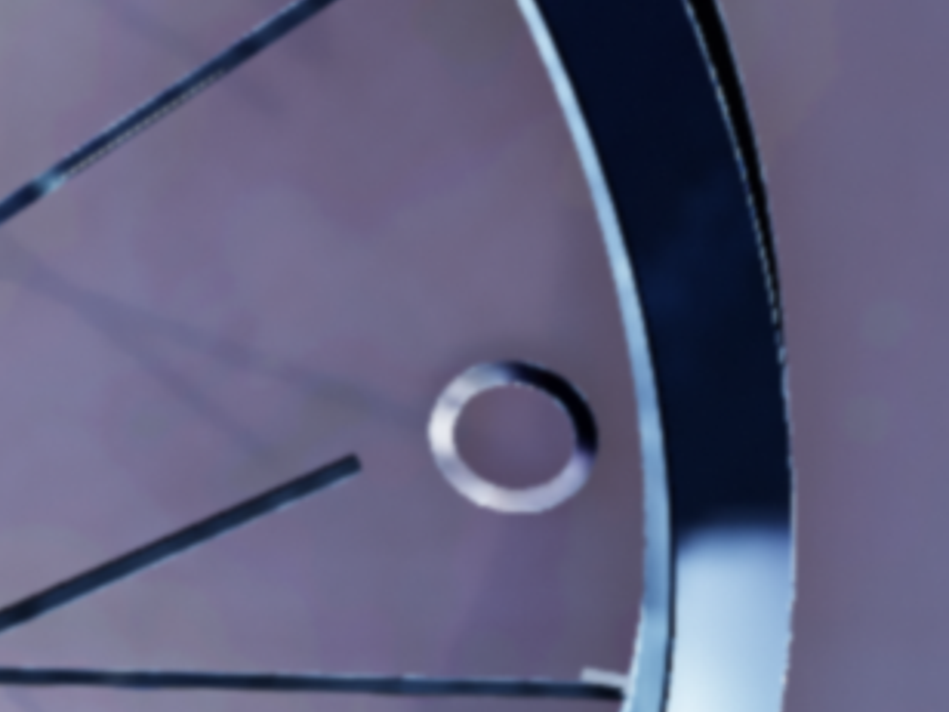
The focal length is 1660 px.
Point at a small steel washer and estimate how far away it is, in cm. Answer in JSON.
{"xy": [522, 371], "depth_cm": 17.4}
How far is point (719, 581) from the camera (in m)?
0.151
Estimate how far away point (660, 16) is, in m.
0.130
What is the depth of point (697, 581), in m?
0.151
